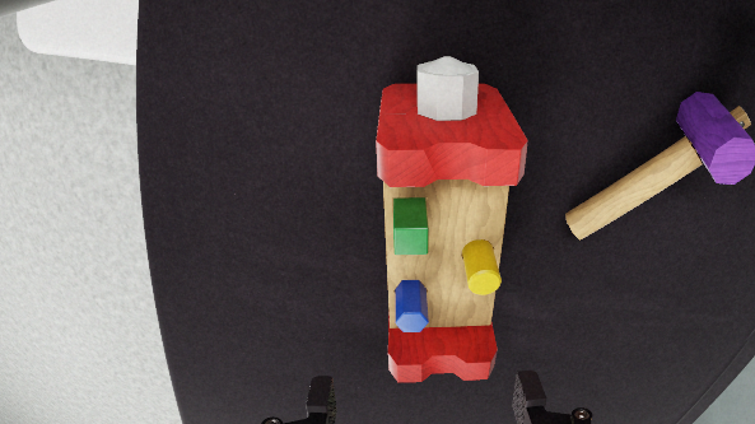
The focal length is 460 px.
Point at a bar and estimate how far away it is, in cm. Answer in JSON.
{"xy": [439, 87], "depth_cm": 18.9}
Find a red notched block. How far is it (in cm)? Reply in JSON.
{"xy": [498, 162], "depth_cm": 17.5}
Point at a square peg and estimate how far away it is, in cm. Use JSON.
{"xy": [410, 212], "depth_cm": 20.4}
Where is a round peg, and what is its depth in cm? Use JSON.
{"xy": [476, 271], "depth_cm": 20.8}
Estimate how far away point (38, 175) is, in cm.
107.4
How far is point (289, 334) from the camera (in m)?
0.34
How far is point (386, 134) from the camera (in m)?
0.18
